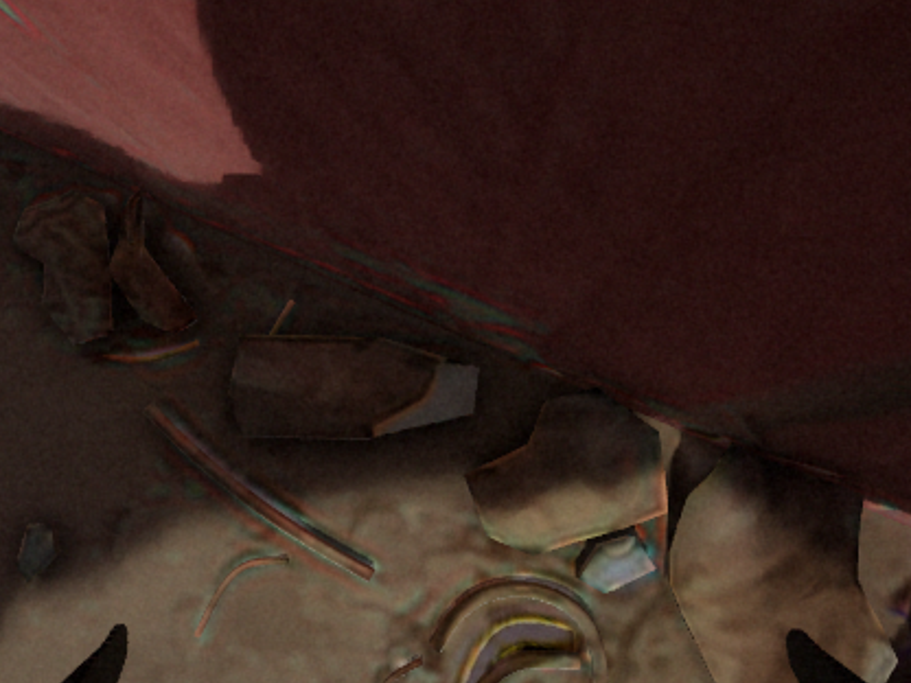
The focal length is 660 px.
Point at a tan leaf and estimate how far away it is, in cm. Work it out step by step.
Pixel: (559, 500)
Opposite edges: (473, 498), (661, 441)
Apparent size = √((661 − 473)² + (498 − 441)²) = 196 px
True size ≈ 5.3 cm
Depth = focal length × true size ÷ apparent size = 660 × 5.3 ÷ 196 = 17.8 cm
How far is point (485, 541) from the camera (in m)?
0.188
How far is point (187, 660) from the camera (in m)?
0.179
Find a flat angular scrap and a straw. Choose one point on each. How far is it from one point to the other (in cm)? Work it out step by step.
Flat angular scrap: pixel (360, 390), depth ≈ 19.2 cm
Straw: pixel (158, 423), depth ≈ 19.5 cm
Gap across the image ≈ 6.1 cm
Depth gap = 19.5 − 19.2 = 0.3 cm
Total distance = √(gap across the image² + depth gap²) = √(6.1² + 0.3²) = 6.1 cm
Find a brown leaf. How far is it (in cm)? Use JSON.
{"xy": [75, 307], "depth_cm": 20.2}
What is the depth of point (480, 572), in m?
0.186
